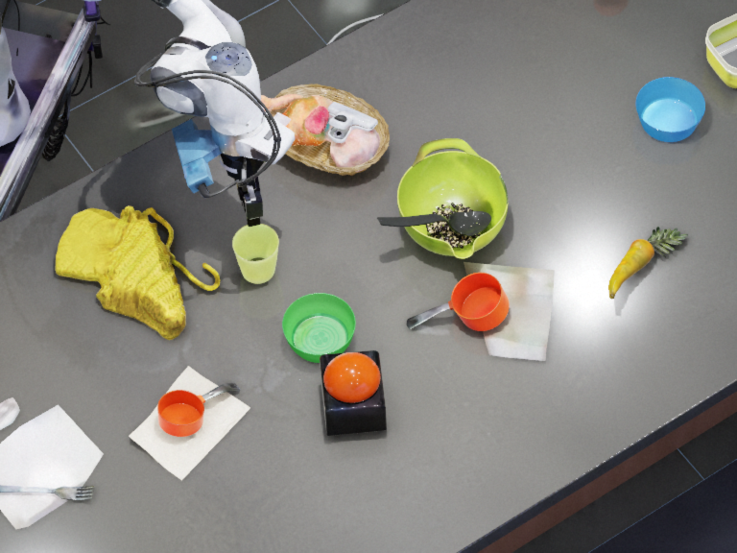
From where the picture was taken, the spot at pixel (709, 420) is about 5.20 m away.
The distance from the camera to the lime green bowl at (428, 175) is 4.41 m.
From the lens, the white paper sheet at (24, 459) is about 4.17 m away.
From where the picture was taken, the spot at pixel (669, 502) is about 5.14 m away.
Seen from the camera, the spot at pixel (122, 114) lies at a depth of 5.71 m.
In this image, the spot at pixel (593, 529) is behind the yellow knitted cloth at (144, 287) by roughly 0.82 m.
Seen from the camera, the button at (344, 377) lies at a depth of 4.11 m.
